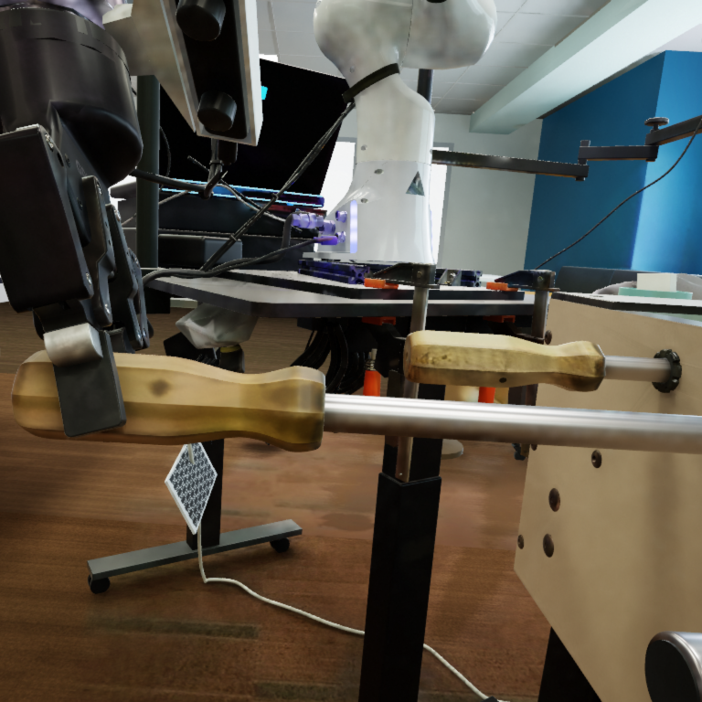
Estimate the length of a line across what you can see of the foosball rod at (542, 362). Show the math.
Physical span: about 17.5 cm
Edges: (403, 355), (670, 370)
Apparent span = sqrt((670 - 403)^2 + (370 - 355)^2) = 267 px
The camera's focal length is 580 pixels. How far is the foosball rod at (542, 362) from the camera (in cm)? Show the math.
Distance = focal length * physical span / apparent span = 580 * 17.5 / 267 = 38.0 cm
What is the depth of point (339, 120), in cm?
84.2
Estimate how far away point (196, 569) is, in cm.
157.8
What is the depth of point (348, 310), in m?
0.620
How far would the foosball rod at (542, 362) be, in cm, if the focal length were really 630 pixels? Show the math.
Distance = focal length * physical span / apparent span = 630 * 17.5 / 267 = 41.3 cm
